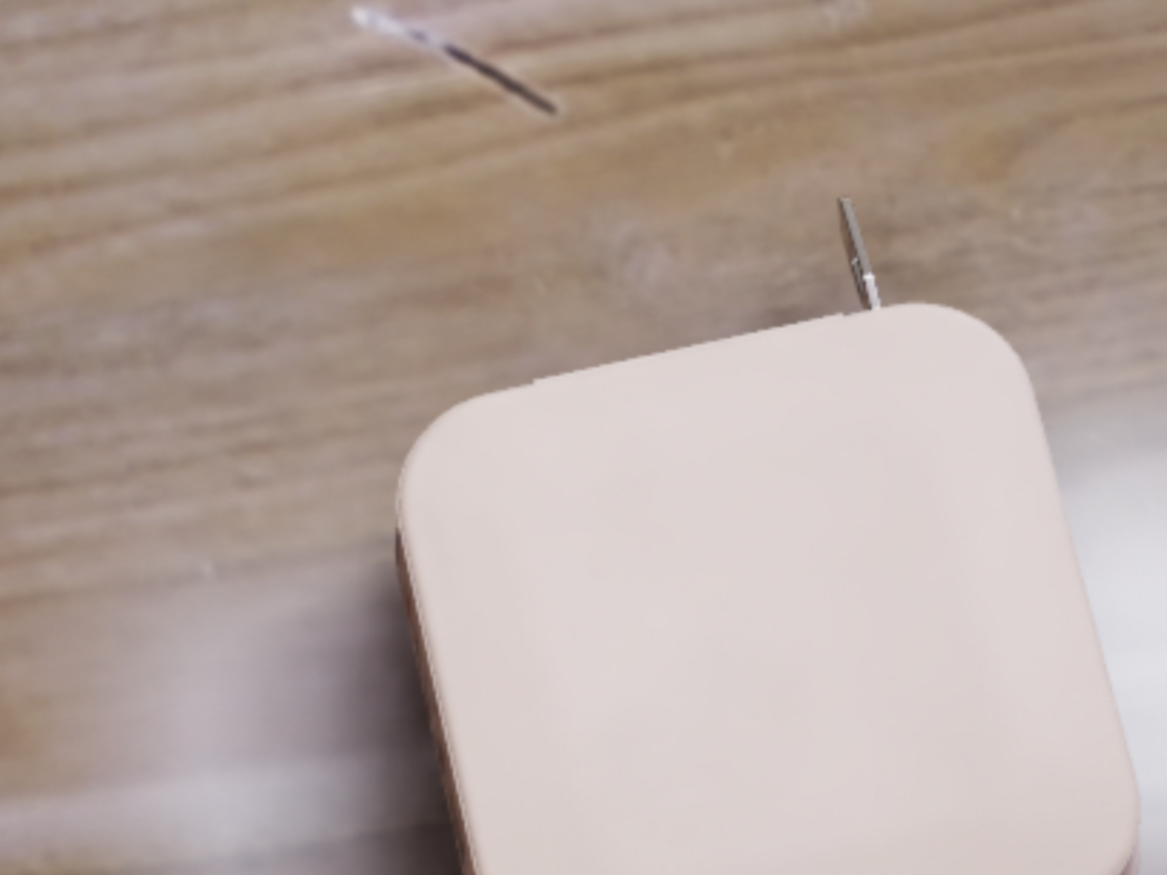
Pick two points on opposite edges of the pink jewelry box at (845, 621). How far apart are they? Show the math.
Real size ~ 9.8 cm
Opposite edges: (430, 725), (1077, 563)
Apparent size = sqrt((1077 - 430)**2 + (725 - 563)**2) = 667 px
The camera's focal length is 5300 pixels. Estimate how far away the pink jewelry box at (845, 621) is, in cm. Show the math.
Depth = focal length * real size / apparent size = 5300 * 9.8 / 667 = 77.9 cm
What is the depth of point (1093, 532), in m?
0.832
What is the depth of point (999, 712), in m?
0.770
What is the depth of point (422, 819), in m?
0.827
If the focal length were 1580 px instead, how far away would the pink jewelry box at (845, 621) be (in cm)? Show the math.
Depth = focal length * real size / apparent size = 1580 * 9.8 / 667 = 23.2 cm
